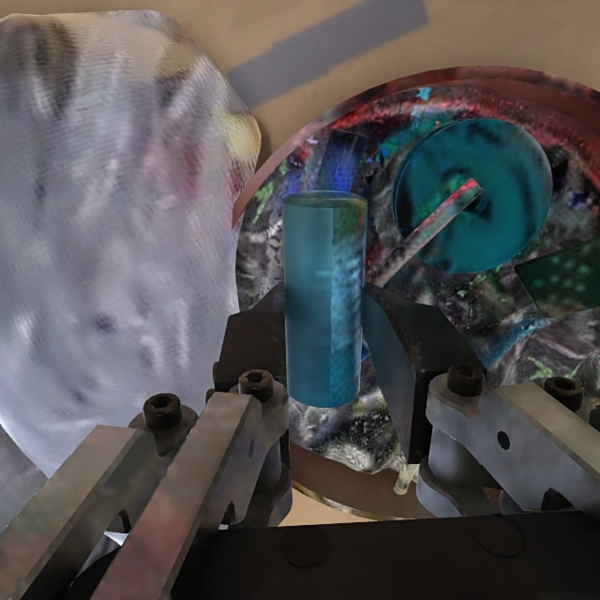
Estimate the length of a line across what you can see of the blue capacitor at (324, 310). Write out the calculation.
Actual span ≈ 6.2 cm
Endpoints: (324, 190), (324, 407)
Span in the image = 407 - 190 = 217 px
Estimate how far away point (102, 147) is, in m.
0.112
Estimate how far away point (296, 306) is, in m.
0.125
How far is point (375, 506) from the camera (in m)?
0.172
